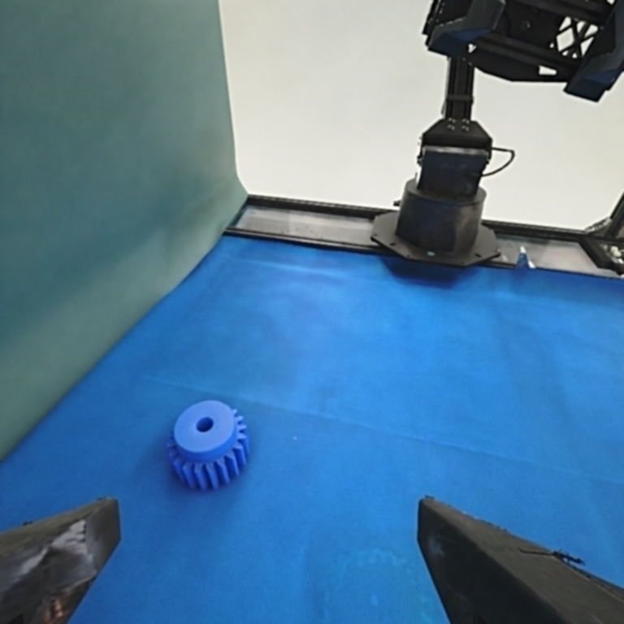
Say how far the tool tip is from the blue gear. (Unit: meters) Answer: 0.213 metres
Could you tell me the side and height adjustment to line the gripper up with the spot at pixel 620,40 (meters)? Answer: 0.197 metres to the right, 0.188 metres up
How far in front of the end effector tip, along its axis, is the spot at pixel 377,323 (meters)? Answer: 0.382 metres
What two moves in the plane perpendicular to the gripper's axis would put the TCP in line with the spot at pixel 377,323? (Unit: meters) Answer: 0.098 metres to the right, 0.034 metres down
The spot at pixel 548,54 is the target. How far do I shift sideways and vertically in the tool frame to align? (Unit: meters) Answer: 0.188 metres to the right, 0.208 metres up
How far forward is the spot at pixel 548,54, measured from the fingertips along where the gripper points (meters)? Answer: 0.215 metres
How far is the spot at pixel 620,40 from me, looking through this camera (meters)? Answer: 0.212 metres
